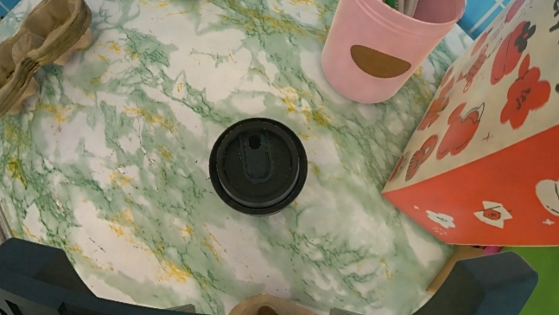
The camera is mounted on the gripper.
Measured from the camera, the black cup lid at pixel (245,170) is 9.8in away.
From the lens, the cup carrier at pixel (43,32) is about 12.2in away.
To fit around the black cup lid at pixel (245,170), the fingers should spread 3.5in.
